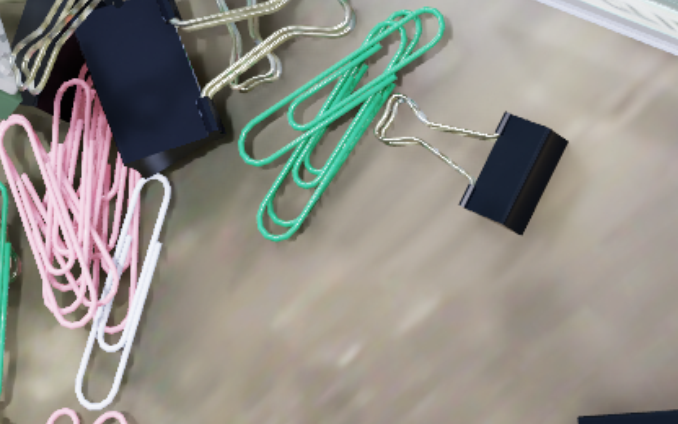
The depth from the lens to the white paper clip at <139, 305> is 40.8 centimetres.
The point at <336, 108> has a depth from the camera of 39.6 centimetres.
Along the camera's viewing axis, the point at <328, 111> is 39.7 centimetres out.
